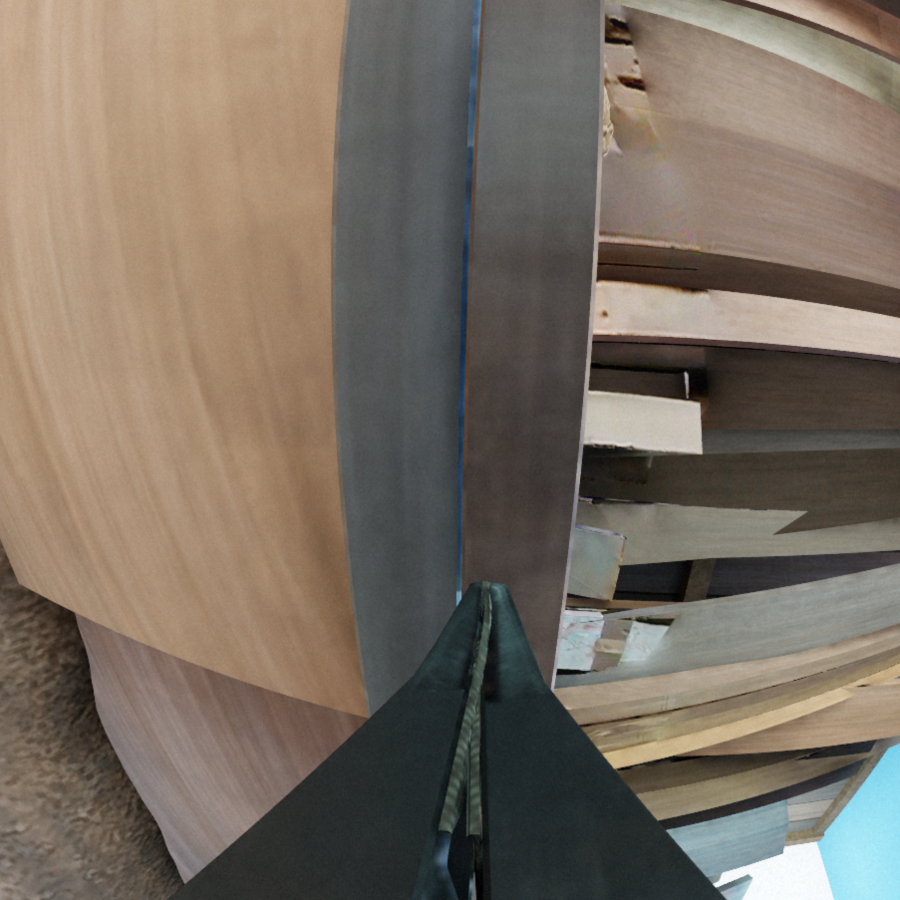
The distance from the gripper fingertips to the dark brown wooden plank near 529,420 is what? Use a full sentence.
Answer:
The gap from the gripper tips to the dark brown wooden plank near 529,420 is around 49 mm.
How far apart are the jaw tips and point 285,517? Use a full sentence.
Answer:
Point 285,517 is located 161 mm from the end effector's fingertips.
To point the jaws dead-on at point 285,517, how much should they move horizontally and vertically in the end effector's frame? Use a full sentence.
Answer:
Aligning the claw with point 285,517 in the gripper's own frame takes 96 mm to the left and 63 mm down.
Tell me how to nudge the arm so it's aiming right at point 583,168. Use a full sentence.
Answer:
Getting the TCP in line with point 583,168 takes 21 mm to the right and 78 mm up.
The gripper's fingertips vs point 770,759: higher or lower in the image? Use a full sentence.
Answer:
The gripper's fingertips are higher in the image.
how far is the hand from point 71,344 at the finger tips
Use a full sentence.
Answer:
From the fingertips, the distance to point 71,344 comes to 268 mm.
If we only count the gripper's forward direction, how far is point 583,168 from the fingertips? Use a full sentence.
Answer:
Projected onto the approach axis, the distance from the fingertips to point 583,168 comes to 54 mm.
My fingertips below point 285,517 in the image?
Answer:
Yes.
